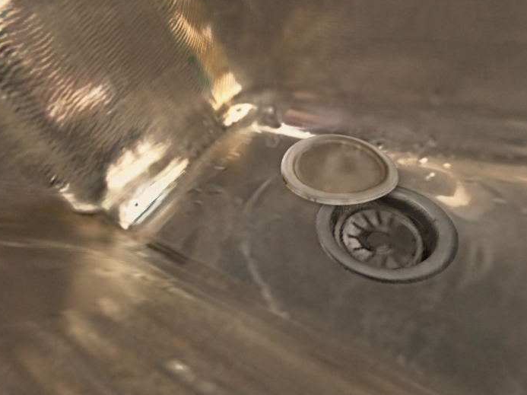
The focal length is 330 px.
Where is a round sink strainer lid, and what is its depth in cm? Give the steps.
Location: (349, 176)
Opposite edges: (281, 169), (396, 169)
Span in the image = 396 − 281 = 115 px
Real span ≈ 9.7 cm
Depth = focal length × real span ÷ span in the image = 330 × 9.7 ÷ 115 = 27.8 cm
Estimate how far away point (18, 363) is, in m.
0.102
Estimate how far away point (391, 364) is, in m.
0.172
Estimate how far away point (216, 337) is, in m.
0.153
